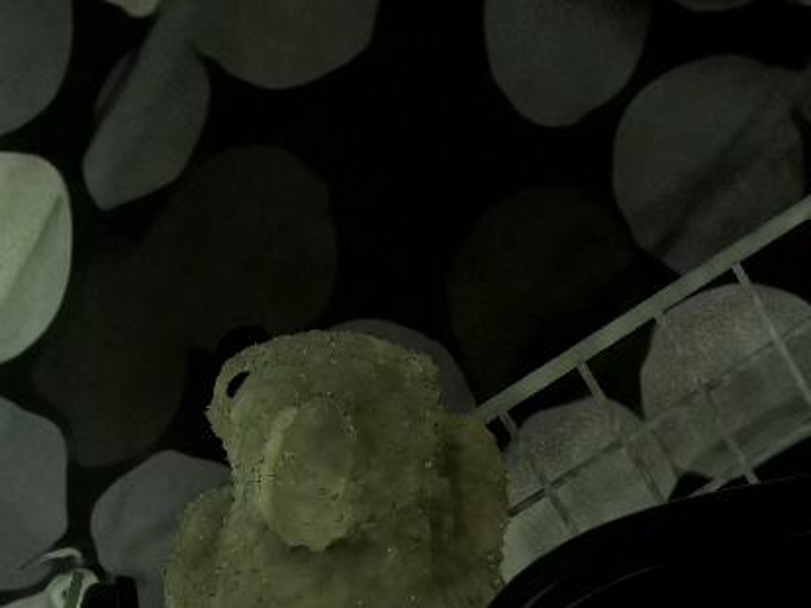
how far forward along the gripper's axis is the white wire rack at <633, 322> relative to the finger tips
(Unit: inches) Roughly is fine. About 7 in
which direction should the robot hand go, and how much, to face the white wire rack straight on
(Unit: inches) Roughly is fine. 3 in to the right, 0 in up
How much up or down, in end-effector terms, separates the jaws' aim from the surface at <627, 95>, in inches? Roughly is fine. 3 in up
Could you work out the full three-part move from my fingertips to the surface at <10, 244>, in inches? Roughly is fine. 5 in to the left, 0 in up, 12 in forward
